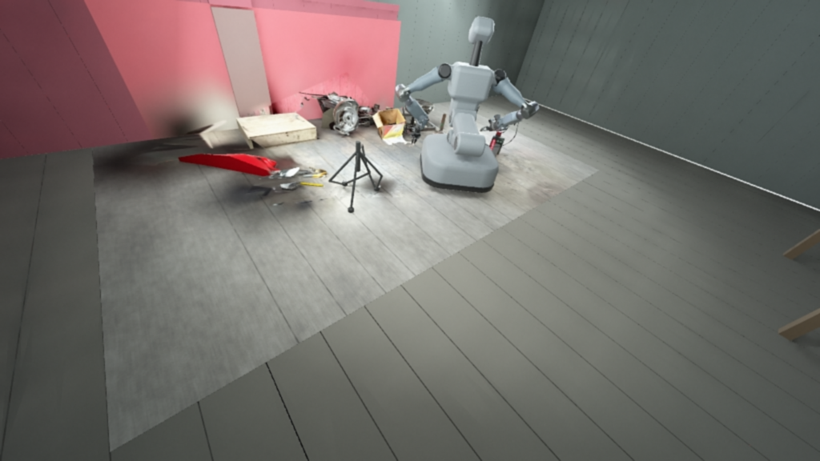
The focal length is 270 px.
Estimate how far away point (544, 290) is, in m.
1.547
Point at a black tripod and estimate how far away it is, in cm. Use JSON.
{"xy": [358, 160], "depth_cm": 179.6}
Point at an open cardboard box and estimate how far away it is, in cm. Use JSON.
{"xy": [396, 121], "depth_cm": 287.6}
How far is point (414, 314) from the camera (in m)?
1.322
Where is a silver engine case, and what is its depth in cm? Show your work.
Pixel: (348, 115)
Opposite edges: (333, 128), (357, 107)
Size in pixels = √((357 - 333)² + (128 - 107)²) = 32 px
Actual size ≈ 31.0 cm
Depth = focal length · actual size / size in pixels = 270 · 31.0 / 32 = 261.6 cm
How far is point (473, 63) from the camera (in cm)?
201.0
